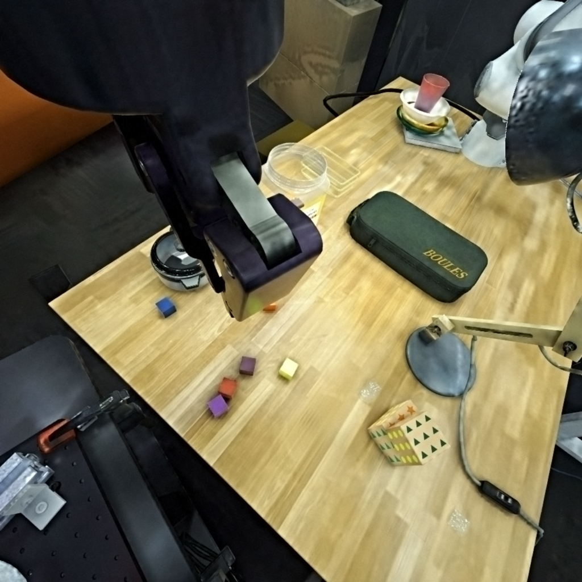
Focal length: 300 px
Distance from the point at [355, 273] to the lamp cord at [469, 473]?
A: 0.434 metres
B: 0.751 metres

A

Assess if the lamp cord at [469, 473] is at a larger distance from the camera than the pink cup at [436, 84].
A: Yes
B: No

B

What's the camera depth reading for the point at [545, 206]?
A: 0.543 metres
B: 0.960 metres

B

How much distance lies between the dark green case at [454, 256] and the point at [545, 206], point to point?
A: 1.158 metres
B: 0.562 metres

B

